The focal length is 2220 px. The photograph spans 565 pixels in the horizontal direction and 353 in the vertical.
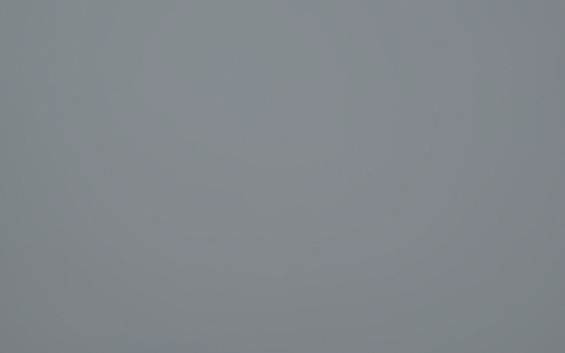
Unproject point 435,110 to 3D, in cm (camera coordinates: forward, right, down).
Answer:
(104.4, 7.2, -3.1)

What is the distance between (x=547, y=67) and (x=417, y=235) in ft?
0.499

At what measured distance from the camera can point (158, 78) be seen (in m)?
1.054

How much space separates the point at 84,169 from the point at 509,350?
0.255 m

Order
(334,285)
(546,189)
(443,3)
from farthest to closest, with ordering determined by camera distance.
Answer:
(334,285)
(546,189)
(443,3)

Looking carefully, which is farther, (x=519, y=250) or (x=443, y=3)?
(x=519, y=250)

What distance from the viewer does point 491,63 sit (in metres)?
1.010

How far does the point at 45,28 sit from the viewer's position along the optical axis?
1.037 metres

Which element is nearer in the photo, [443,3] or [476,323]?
[443,3]

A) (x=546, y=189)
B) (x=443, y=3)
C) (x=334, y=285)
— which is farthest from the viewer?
(x=334, y=285)

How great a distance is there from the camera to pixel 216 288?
46.94 inches

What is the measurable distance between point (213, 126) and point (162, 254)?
120 millimetres

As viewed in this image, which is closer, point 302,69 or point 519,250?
point 302,69

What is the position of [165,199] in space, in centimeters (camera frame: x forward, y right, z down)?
(113.3, -6.0, 1.2)

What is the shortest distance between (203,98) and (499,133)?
14.2cm

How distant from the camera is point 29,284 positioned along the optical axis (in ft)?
3.989

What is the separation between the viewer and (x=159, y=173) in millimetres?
1116

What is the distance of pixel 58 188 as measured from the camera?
1.139 m

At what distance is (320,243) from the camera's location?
1.144 m

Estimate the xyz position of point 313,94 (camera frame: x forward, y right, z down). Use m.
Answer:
(1.047, 0.015, -0.039)

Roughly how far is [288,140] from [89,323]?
0.219 meters

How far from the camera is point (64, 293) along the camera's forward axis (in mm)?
1218
